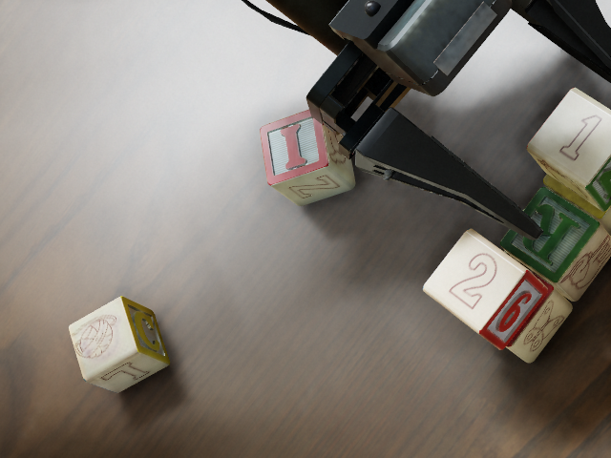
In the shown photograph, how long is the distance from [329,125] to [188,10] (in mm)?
170

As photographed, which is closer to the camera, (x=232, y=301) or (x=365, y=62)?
(x=365, y=62)

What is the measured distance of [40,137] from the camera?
2.310 feet

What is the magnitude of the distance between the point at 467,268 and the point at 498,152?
0.092 metres

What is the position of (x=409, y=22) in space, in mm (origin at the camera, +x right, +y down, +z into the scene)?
(33, -66, 437)

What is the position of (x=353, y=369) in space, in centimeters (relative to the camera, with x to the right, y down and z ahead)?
(2.1, 6.0, 59.0)

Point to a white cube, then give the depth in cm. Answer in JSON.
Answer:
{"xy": [114, 330], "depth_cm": 61.3}

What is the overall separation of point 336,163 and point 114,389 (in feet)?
0.482

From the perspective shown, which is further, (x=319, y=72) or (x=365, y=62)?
(x=319, y=72)

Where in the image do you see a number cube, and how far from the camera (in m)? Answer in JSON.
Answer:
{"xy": [502, 288], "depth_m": 0.507}

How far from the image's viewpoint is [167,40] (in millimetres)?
688

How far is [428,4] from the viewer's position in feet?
1.432

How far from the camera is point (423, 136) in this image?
502mm

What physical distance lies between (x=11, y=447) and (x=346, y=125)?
0.249m

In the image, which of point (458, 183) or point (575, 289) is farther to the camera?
point (575, 289)

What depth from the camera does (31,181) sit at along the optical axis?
2.290ft

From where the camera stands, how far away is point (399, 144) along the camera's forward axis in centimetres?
50.0

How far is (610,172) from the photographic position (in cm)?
51.2

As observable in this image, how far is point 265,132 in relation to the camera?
610 millimetres
